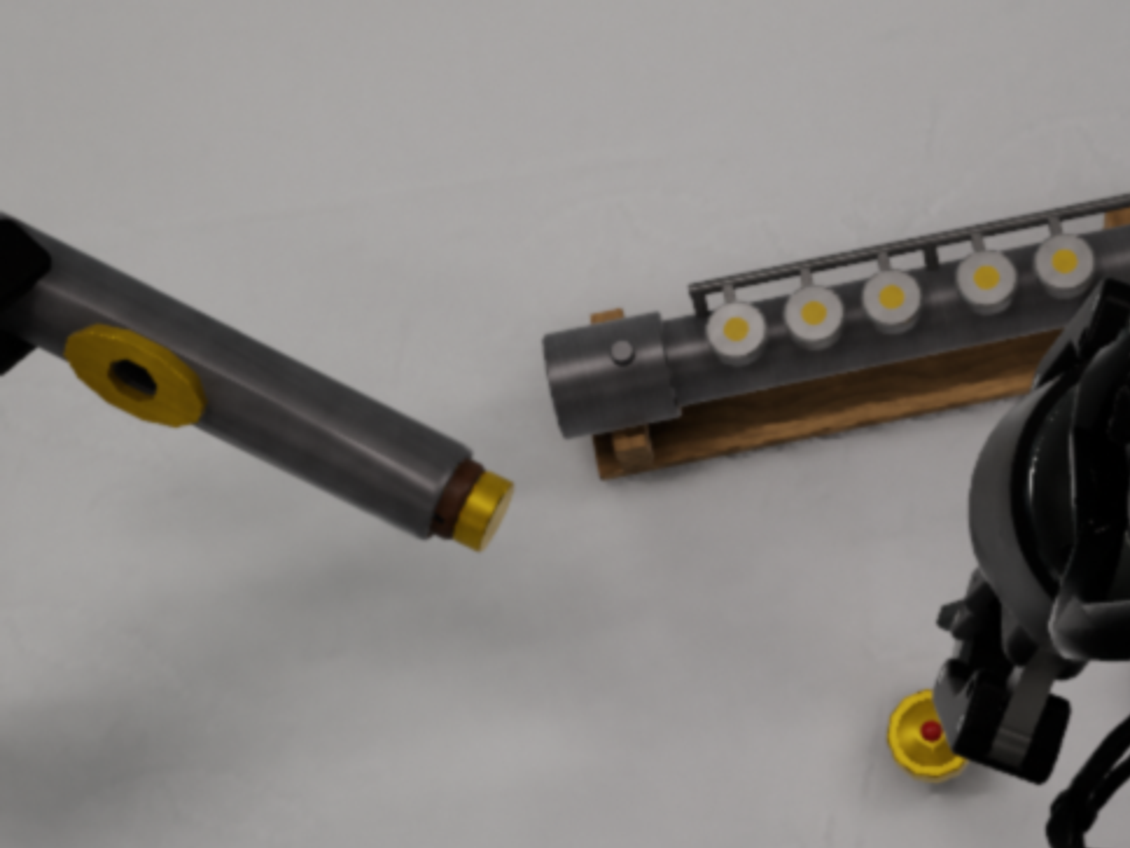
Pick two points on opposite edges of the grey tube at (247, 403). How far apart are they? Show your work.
True span ≈ 14.0 cm
Endpoints: (25, 292), (439, 499)
Apparent span = √((439 - 25)² + (499 - 292)²) = 463 px
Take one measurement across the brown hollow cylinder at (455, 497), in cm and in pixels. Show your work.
True span ≈ 2.5 cm
Endpoints: (437, 536), (474, 460)
Apparent span = √((474 - 437)² + (536 - 460)²) = 85 px
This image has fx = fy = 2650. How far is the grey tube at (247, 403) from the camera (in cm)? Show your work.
Distance from the camera = focal length · true span / apparent span = 2650 · 14.0 / 463 = 80.1 cm
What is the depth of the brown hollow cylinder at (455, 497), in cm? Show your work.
Distance from the camera = focal length · true span / apparent span = 2650 · 2.5 / 85 = 77.9 cm
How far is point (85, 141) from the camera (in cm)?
104.1
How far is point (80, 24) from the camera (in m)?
1.06
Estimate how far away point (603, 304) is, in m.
1.00
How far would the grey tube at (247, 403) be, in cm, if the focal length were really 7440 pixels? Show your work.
Distance from the camera = focal length · true span / apparent span = 7440 · 14.0 / 463 = 225.0 cm
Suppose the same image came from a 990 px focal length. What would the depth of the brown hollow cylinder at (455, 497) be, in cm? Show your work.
Distance from the camera = focal length · true span / apparent span = 990 · 2.5 / 85 = 29.1 cm
